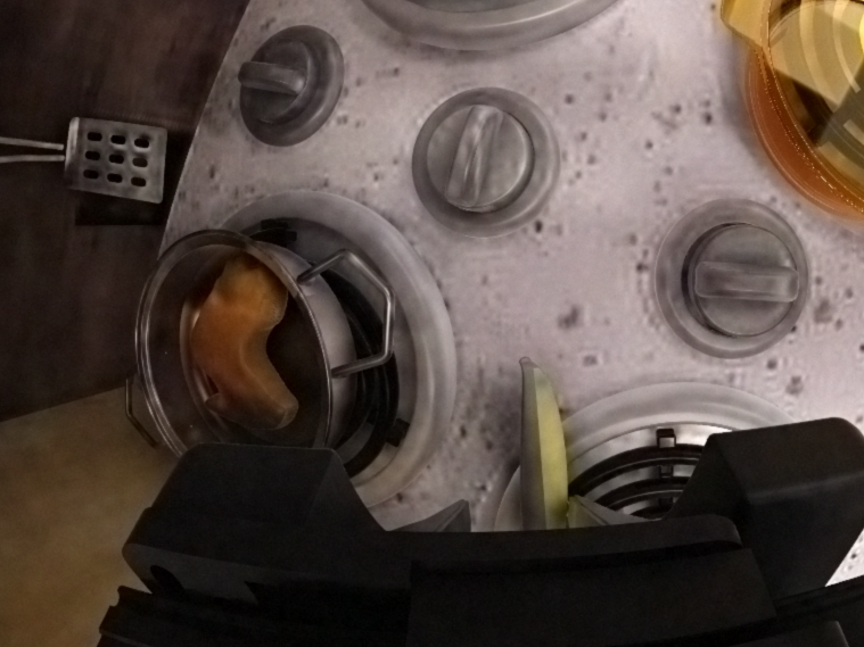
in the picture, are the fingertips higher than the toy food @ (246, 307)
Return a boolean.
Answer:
false
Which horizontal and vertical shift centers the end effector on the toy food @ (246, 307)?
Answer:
left by 92 mm, up by 53 mm
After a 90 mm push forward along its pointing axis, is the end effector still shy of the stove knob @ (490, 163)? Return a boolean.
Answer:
false
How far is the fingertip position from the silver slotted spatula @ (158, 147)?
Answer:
around 191 mm
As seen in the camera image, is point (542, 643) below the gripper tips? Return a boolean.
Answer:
true
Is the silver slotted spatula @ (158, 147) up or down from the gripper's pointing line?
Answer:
up
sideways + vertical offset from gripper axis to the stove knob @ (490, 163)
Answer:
left by 8 mm, up by 93 mm
